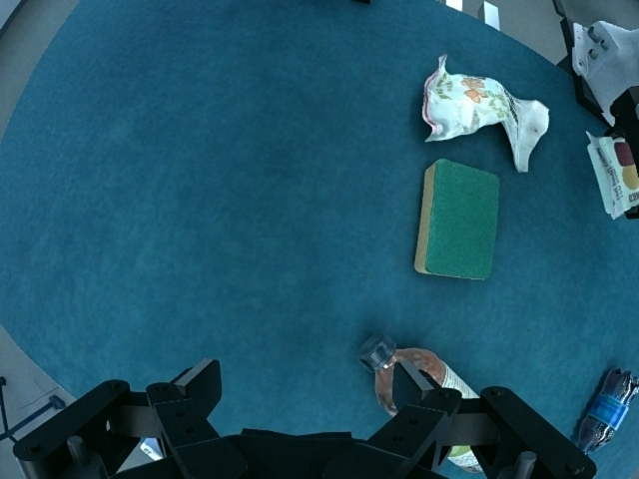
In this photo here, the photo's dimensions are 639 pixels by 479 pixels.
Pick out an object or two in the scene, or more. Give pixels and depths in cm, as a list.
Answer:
- drink bottle [609, 390]: 21.7 cm

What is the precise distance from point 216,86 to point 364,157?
0.593ft

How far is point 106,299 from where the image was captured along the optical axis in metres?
0.26

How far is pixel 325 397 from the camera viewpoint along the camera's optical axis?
25.1 cm

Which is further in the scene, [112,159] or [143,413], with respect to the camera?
[112,159]

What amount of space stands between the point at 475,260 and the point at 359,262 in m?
0.10

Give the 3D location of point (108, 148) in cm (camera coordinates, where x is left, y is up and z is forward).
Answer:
(25.2, 10.9, 27.2)

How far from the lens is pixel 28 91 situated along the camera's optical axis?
0.28 metres

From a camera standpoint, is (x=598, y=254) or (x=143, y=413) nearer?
(x=143, y=413)

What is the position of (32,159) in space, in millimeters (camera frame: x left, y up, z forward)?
(432, 121, 273)

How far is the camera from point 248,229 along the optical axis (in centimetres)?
26.3

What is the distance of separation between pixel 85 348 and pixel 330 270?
31.1 cm

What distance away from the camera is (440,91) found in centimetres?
24.2

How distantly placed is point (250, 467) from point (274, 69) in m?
0.33

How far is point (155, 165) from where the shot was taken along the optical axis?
269 mm

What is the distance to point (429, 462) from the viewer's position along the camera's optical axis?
2.41 inches

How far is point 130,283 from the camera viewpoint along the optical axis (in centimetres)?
26.0
